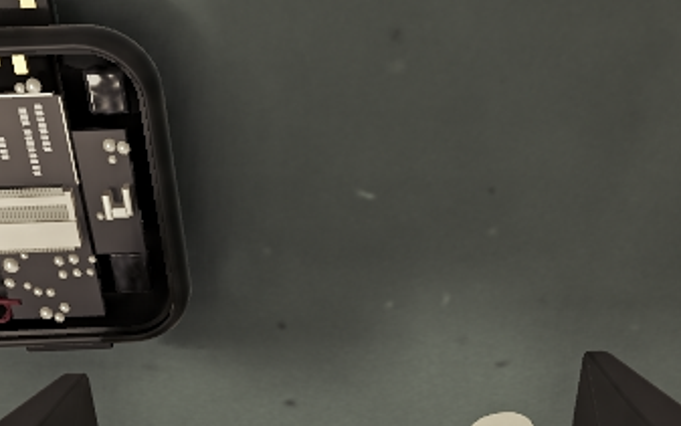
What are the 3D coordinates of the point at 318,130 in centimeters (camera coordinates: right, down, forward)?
(-0.3, -1.1, 11.3)

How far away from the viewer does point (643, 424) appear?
8.8 cm

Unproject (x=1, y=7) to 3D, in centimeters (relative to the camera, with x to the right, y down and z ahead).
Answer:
(-3.9, -2.4, 10.0)

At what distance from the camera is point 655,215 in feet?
0.40

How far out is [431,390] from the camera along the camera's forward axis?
13.7 cm

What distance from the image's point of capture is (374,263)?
4.88 inches

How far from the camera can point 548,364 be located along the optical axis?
135 millimetres

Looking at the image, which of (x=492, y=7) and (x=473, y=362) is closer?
(x=492, y=7)

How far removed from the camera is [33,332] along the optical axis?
0.12 m

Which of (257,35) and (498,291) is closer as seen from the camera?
(257,35)

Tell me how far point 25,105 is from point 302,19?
0.113 feet

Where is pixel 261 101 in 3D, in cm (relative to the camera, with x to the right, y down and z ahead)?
(-1.0, -1.4, 11.1)

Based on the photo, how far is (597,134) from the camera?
114 mm

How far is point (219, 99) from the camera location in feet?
0.36

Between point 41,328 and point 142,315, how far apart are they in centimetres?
1.4

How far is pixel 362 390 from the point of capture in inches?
5.38

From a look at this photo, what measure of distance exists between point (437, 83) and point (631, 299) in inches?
1.82

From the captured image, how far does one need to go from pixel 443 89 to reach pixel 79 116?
0.151 ft

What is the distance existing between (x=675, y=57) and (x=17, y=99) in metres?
0.08
